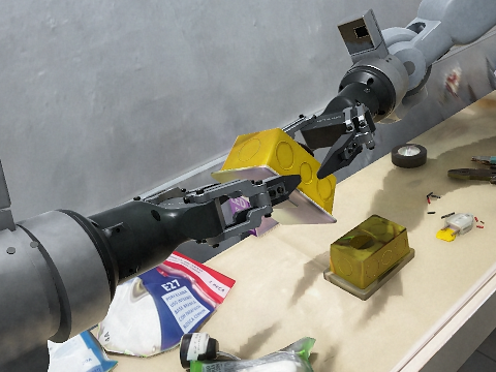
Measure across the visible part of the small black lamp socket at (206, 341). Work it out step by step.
Real span ≈ 3.0 cm
Opposite edges: (205, 331), (210, 359)
Span in the image = √((210 − 205)² + (359 − 331)²) = 28 px
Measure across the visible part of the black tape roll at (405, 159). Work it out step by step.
Real span ≈ 6.5 cm
Opposite edges: (390, 156), (426, 156)
Span in the image = 426 − 390 = 36 px
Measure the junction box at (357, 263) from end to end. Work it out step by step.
Real span ≈ 12.1 cm
Opposite edges: (334, 285), (401, 225)
Span in the image = √((401 − 334)² + (285 − 225)²) = 90 px
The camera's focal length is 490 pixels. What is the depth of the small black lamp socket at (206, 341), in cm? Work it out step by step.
Depth = focal length × real span ÷ span in the image = 490 × 3.0 ÷ 28 = 52.5 cm
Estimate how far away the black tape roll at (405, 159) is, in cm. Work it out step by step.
Depth = focal length × real span ÷ span in the image = 490 × 6.5 ÷ 36 = 88.5 cm
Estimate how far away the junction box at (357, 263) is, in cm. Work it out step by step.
Depth = focal length × real span ÷ span in the image = 490 × 12.1 ÷ 90 = 65.9 cm
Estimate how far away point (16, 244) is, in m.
0.253
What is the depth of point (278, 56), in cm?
77.7
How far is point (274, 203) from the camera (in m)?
0.381
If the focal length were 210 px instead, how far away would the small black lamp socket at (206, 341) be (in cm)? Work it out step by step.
Depth = focal length × real span ÷ span in the image = 210 × 3.0 ÷ 28 = 22.5 cm
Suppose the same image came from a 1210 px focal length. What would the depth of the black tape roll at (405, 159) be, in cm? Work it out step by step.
Depth = focal length × real span ÷ span in the image = 1210 × 6.5 ÷ 36 = 218.5 cm
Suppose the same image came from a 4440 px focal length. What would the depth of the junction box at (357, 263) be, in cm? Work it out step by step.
Depth = focal length × real span ÷ span in the image = 4440 × 12.1 ÷ 90 = 596.9 cm
